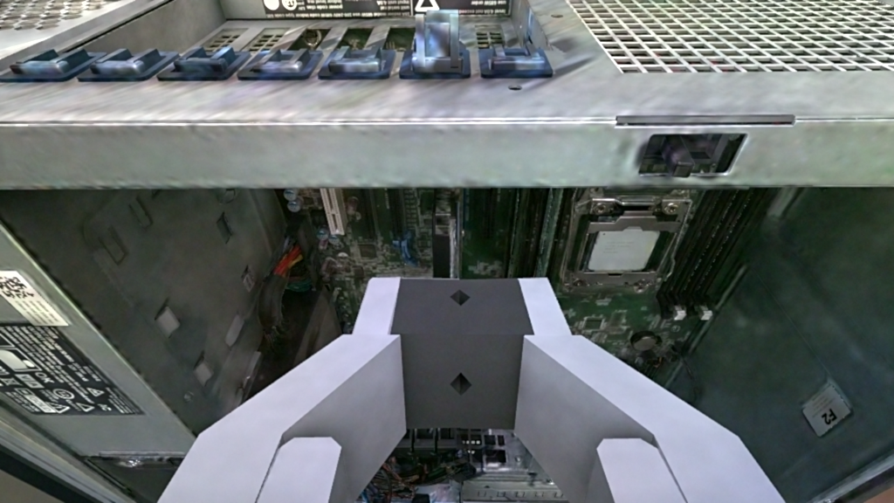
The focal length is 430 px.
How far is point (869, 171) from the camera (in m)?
0.094
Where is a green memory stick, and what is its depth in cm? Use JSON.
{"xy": [544, 258], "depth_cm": 28.1}
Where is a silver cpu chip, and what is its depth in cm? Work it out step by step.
Pixel: (623, 258)
Endpoints: (587, 250), (652, 250)
Size in pixels = 652 - 587 = 65 px
Actual size ≈ 4.3 cm
Distance = focal length * actual size / size in pixels = 430 * 4.3 / 65 = 28.4 cm
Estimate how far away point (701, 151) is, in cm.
10.0
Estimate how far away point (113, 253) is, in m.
0.153
